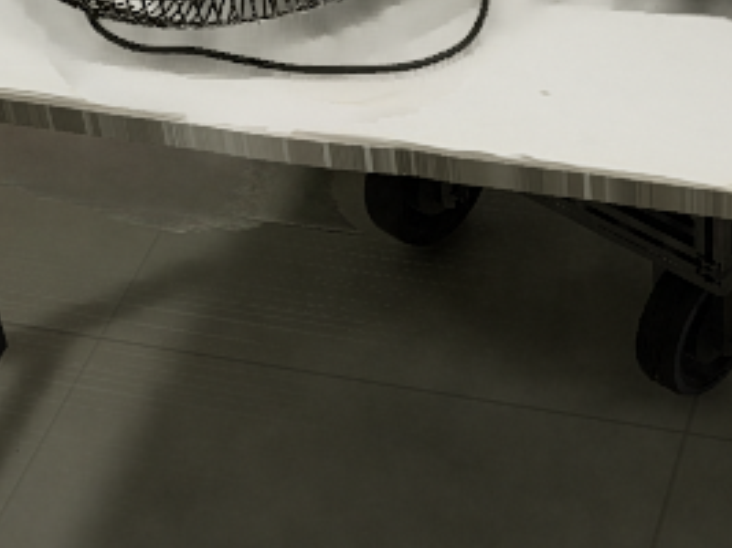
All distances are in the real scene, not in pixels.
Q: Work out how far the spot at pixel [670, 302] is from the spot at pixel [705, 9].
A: 0.83 meters.
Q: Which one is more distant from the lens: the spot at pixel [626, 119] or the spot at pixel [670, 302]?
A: The spot at pixel [670, 302].
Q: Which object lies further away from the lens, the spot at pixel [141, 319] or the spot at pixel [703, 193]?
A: The spot at pixel [141, 319].
